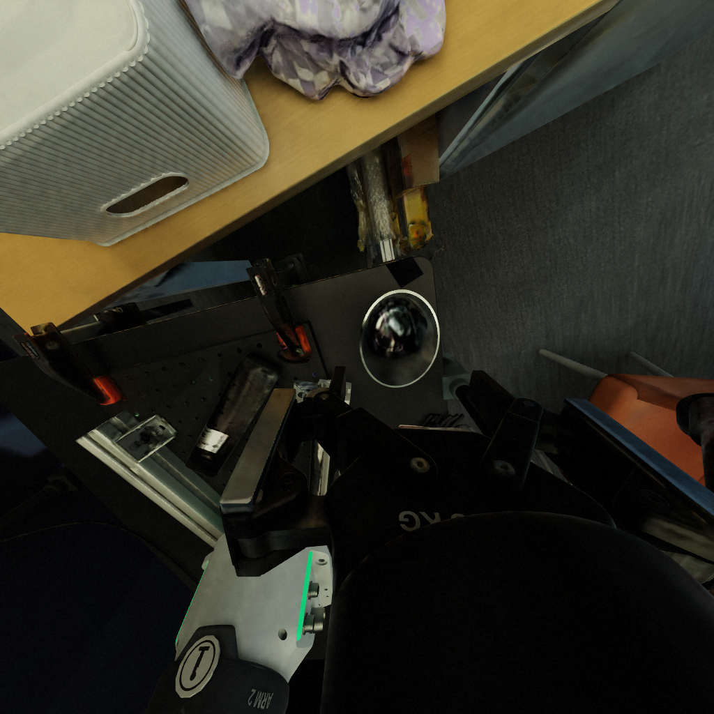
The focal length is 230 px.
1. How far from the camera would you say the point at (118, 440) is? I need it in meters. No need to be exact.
around 0.28 m
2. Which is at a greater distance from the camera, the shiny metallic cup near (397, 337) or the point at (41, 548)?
the point at (41, 548)
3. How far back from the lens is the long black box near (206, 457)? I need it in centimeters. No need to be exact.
around 30 cm
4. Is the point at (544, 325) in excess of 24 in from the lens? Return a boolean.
true
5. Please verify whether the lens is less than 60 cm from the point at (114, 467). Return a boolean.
true
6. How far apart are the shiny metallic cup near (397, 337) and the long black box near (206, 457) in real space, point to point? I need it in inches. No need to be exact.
around 11 in
